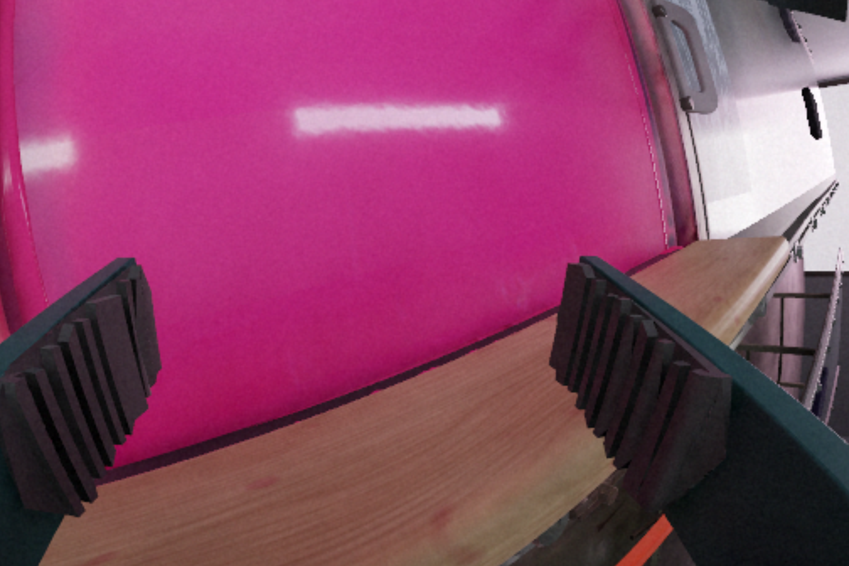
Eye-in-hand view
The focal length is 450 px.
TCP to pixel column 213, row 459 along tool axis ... 1.2 inches.
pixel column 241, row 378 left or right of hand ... Left.
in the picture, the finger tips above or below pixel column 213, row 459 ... Above.
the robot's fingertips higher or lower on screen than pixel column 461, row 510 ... Higher.
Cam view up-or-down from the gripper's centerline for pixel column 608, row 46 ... Up.
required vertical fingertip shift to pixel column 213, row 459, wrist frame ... Down: 2.6 inches.
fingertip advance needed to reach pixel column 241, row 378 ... 3.0 inches.
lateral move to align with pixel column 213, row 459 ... Left: 1.9 inches.
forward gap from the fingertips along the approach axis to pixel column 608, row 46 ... 11.1 inches.
